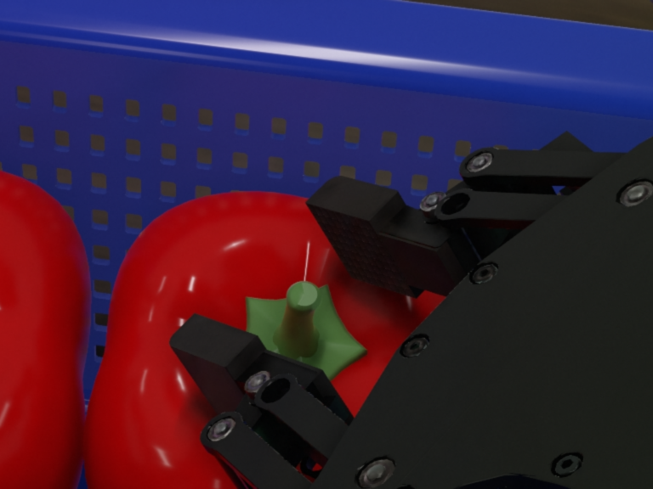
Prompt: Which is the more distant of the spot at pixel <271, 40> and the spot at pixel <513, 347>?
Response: spot at pixel <271, 40>

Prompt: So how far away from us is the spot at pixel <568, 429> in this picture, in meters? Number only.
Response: 0.314

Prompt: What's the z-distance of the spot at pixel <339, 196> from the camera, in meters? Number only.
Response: 0.394

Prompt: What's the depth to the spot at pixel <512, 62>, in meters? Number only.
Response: 0.422

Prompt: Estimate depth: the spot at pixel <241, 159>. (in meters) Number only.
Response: 0.538

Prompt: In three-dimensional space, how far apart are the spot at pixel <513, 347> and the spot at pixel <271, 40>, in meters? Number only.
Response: 0.110

